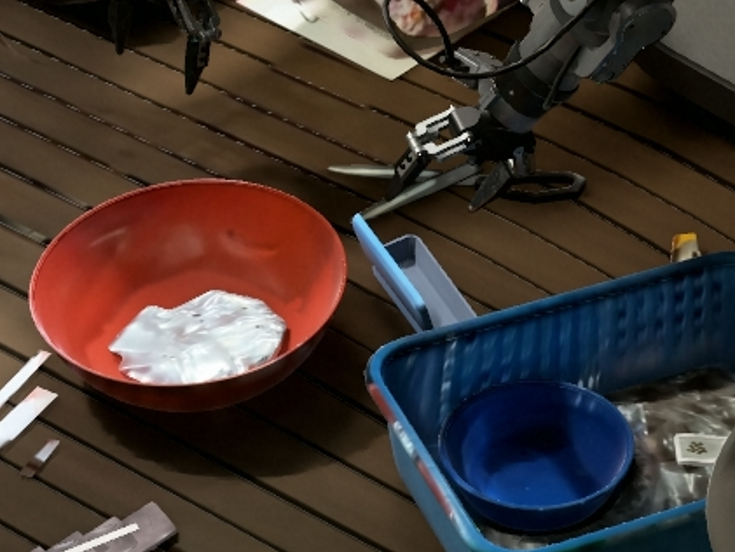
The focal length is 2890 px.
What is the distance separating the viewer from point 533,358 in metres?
2.596

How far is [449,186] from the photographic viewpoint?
9.543 ft

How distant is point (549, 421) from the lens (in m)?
2.601

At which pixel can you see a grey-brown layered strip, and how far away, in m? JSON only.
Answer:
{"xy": [152, 524], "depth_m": 2.532}

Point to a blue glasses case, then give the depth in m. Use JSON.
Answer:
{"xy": [400, 275], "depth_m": 2.687}

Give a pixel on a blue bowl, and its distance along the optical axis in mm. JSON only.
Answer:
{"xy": [561, 470], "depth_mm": 2574}

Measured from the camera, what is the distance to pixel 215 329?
2703 millimetres

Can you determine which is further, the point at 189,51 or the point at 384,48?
the point at 384,48

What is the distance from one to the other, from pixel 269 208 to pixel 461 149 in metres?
0.264

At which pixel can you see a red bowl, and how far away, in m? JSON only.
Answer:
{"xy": [70, 311], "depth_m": 2.718}

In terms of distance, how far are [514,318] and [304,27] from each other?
2.250 ft

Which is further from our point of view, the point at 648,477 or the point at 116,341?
the point at 116,341

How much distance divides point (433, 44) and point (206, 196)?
1.435 feet

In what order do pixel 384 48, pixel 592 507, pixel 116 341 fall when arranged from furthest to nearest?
pixel 384 48, pixel 116 341, pixel 592 507

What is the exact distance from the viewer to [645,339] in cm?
263.5

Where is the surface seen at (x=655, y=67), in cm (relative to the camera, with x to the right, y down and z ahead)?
(29.3, -21.2, 294.6)

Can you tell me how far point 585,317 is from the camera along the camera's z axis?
259.3 cm

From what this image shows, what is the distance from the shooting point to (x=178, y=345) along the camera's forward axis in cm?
268.4

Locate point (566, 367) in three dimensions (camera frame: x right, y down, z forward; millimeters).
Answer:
(180, 83, 2616)

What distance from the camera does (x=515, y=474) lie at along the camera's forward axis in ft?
8.438

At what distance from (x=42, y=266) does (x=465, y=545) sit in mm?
538
